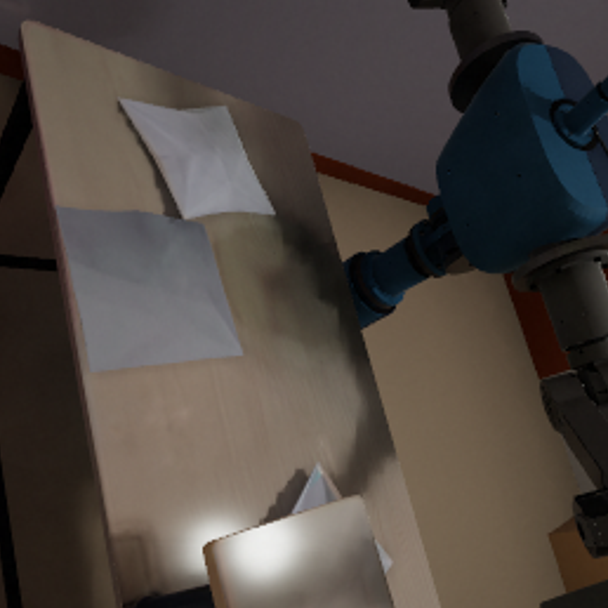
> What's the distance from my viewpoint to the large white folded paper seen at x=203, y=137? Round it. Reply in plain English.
Seen from the camera, the large white folded paper seen at x=203, y=137 lies at a depth of 85 cm.
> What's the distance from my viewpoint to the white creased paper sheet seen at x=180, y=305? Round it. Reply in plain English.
Seen from the camera, the white creased paper sheet seen at x=180, y=305 lies at a depth of 73 cm.
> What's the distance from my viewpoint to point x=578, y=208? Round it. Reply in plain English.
Seen from the camera, point x=578, y=208 lies at a depth of 72 cm.
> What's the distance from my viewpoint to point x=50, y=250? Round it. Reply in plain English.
Seen from the camera, point x=50, y=250 lies at a depth of 146 cm.
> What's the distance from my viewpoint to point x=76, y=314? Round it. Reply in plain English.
Seen from the camera, point x=76, y=314 lies at a depth of 63 cm.
